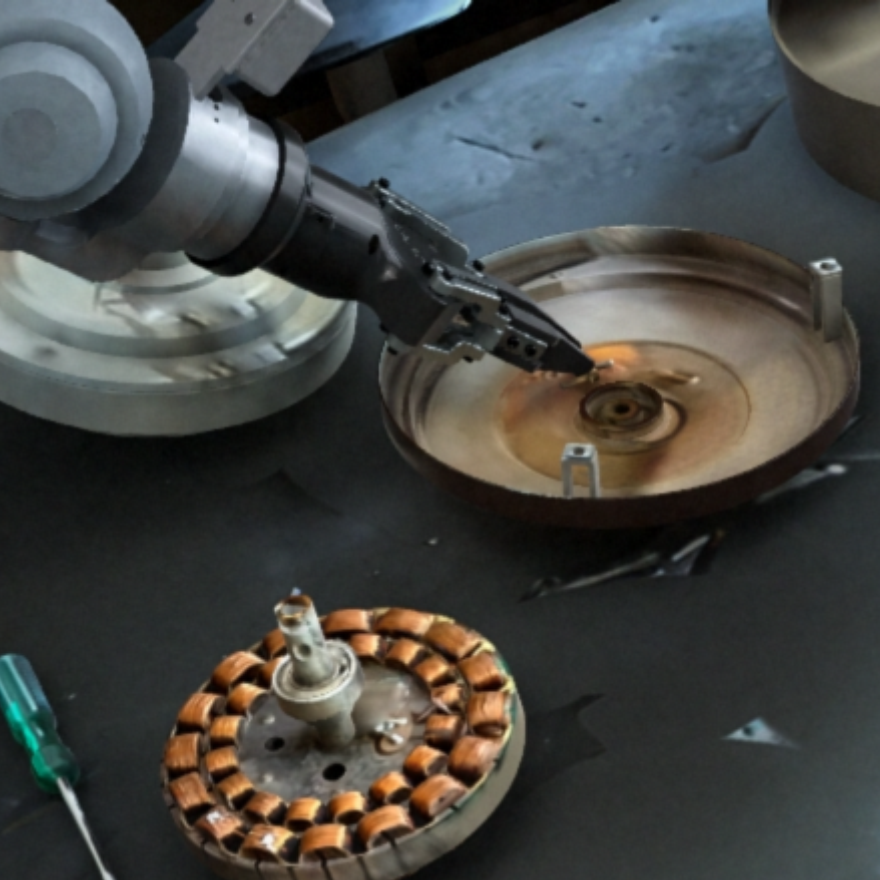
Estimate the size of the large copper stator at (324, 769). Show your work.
Physical size ≈ 14.5 cm
Opposite edges: (218, 875), (467, 627)
Size in the image = √((467 − 218)² + (875 − 627)²) = 351 px
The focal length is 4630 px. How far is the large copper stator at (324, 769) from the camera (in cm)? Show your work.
Depth = focal length × physical size / size in the image = 4630 × 14.5 / 351 = 191.3 cm
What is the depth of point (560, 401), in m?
2.014
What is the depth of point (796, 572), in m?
1.921
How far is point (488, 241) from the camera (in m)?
2.139
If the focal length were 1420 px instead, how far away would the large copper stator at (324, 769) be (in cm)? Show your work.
Depth = focal length × physical size / size in the image = 1420 × 14.5 / 351 = 58.7 cm
